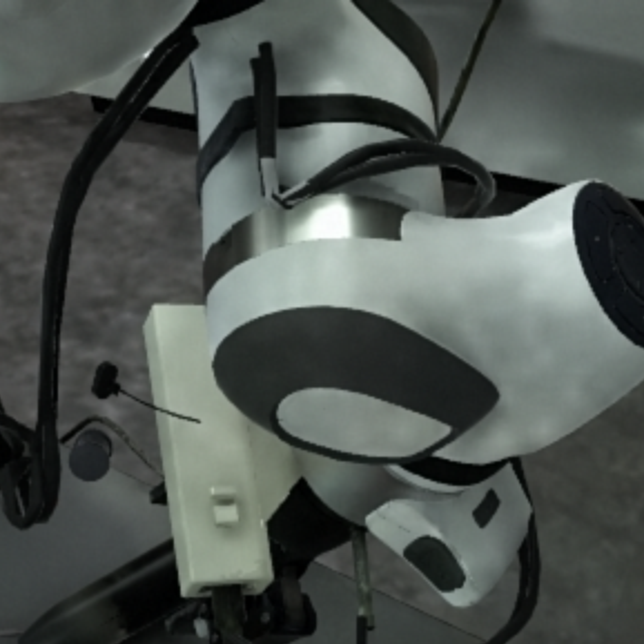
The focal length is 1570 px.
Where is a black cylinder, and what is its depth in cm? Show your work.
Pixel: (45, 640)
Edge pixels: (91, 584), (122, 639)
Apparent size = √((122 - 91)² + (639 - 584)²) = 63 px
Real size ≈ 3.7 cm
Depth = focal length · real size / apparent size = 1570 · 3.7 / 63 = 92.2 cm
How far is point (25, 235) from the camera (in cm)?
220.0
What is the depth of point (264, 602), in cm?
76.1
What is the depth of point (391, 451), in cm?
61.3
